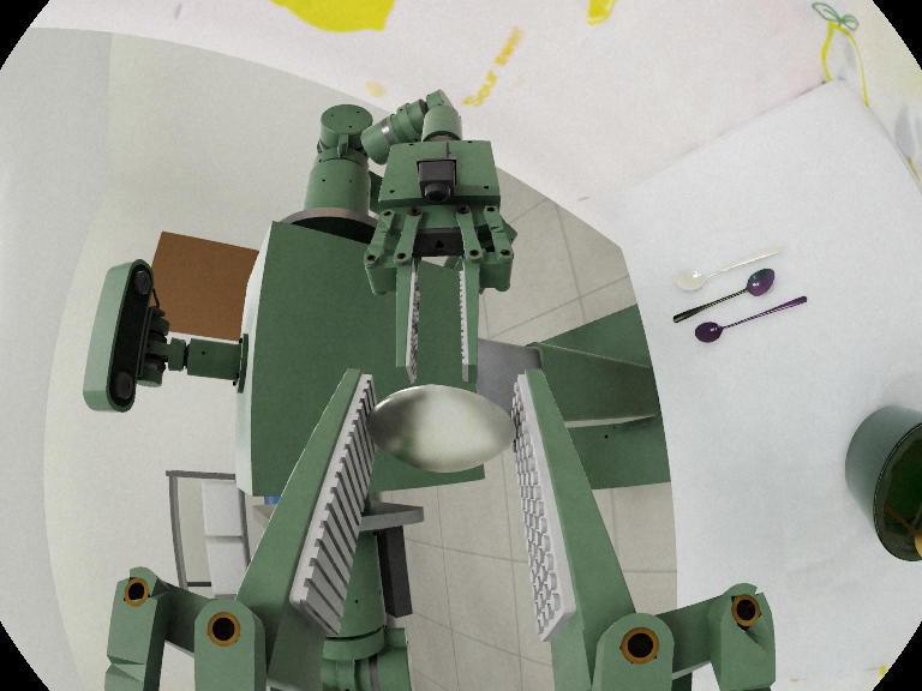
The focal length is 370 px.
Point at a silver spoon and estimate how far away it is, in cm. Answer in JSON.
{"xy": [418, 416], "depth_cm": 8.3}
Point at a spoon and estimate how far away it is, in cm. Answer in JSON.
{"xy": [759, 277], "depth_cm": 44.6}
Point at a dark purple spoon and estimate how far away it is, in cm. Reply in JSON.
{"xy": [706, 336], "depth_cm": 51.4}
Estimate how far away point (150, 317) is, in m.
0.290
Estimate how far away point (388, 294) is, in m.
0.446
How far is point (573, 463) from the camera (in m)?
0.073
